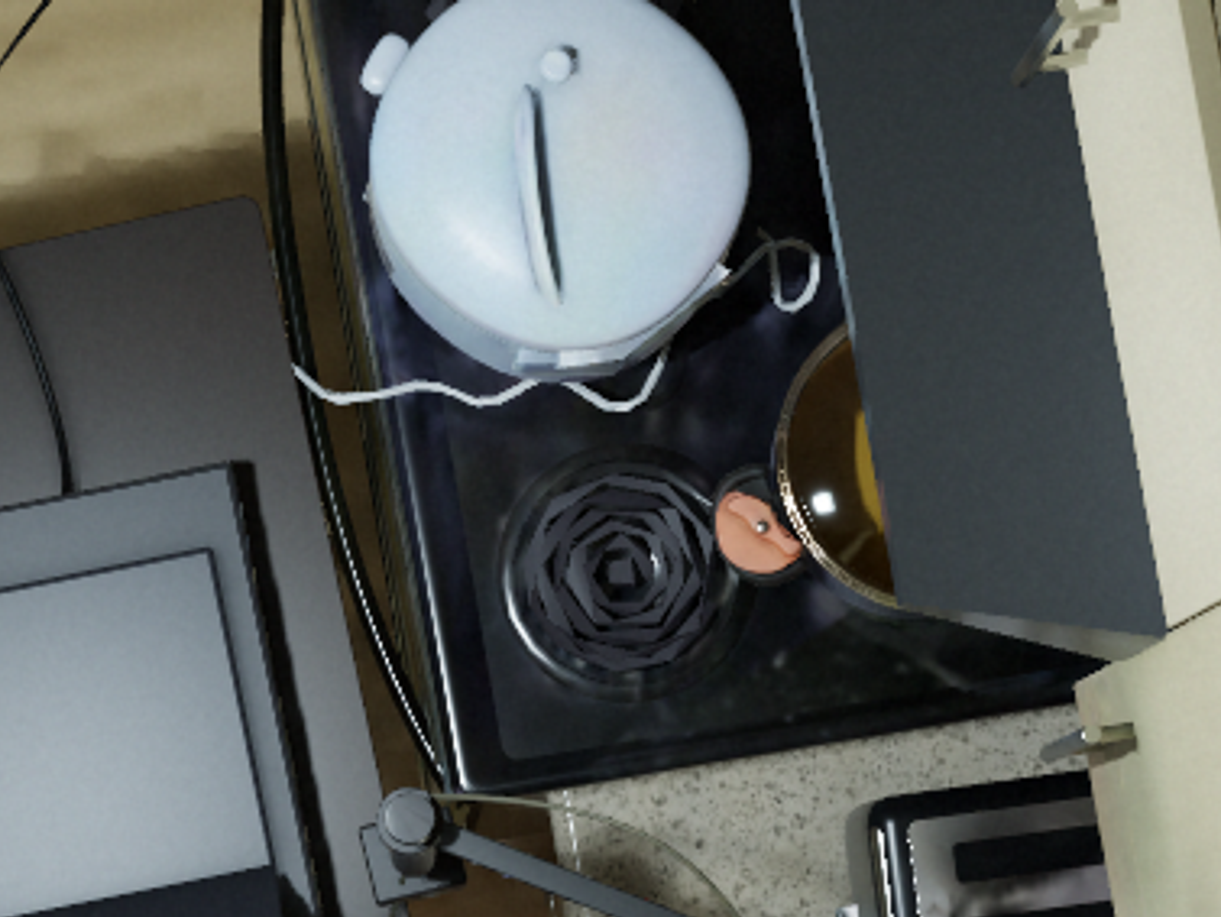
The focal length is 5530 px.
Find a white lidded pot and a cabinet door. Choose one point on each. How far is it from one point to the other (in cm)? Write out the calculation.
White lidded pot: pixel (506, 238), depth ≈ 381.2 cm
Cabinet door: pixel (1183, 834), depth ≈ 317.7 cm
Gap in the image plane ≈ 54.3 cm
Depth gap = 381.2 - 317.7 = 63.5 cm
Distance = sqrt(gap in the image plane^2 + depth gap^2) = sqrt(54.3^2 + 63.5^2) = 83.6 cm
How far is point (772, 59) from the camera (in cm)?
409.2
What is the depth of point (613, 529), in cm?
405.6
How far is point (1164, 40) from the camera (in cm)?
282.3
